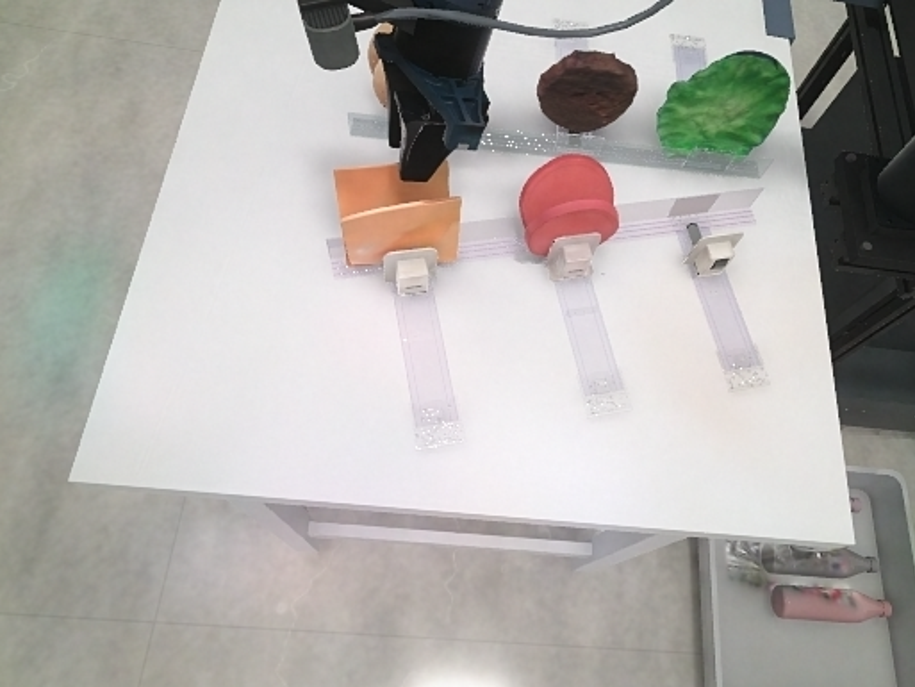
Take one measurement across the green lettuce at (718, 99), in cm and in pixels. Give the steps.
Real size ≈ 11.3 cm
Opposite edges: (667, 94), (786, 106)
Apparent size = √((786 - 667)² + (106 - 94)²) = 120 px
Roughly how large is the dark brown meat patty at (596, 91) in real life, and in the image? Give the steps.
Real size ≈ 8.9 cm
Opposite edges: (536, 91), (638, 91)
Apparent size = 638 - 536 = 102 px
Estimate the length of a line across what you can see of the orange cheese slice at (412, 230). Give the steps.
Real size ≈ 8.8 cm
Opposite edges: (342, 232), (459, 229)
Apparent size = √((459 - 342)² + (232 - 229)²) = 117 px
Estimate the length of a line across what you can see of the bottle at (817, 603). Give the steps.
Real size ≈ 22.2 cm
Opposite edges: (770, 600), (891, 609)
Apparent size = √((891 - 770)² + (609 - 600)²) = 121 px
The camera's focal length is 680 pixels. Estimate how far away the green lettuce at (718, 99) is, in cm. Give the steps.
Depth = focal length · real size / apparent size = 680 · 11.3 / 120 = 64.0 cm
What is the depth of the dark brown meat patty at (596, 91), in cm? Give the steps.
Depth = focal length · real size / apparent size = 680 · 8.9 / 102 = 59.3 cm
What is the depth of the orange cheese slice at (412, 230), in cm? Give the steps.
Depth = focal length · real size / apparent size = 680 · 8.8 / 117 = 51.1 cm
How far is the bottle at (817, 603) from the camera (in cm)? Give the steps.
Depth = focal length · real size / apparent size = 680 · 22.2 / 121 = 124.8 cm
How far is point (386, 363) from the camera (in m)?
0.540
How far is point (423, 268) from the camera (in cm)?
53.6
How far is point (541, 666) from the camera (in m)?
1.165
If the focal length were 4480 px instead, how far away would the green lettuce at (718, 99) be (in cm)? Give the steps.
Depth = focal length · real size / apparent size = 4480 · 11.3 / 120 = 421.9 cm
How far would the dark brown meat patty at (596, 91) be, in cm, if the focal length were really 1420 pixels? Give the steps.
Depth = focal length · real size / apparent size = 1420 · 8.9 / 102 = 123.9 cm
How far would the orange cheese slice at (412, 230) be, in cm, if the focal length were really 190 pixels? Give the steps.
Depth = focal length · real size / apparent size = 190 · 8.8 / 117 = 14.3 cm
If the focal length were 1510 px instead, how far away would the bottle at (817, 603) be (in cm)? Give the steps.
Depth = focal length · real size / apparent size = 1510 · 22.2 / 121 = 277.0 cm
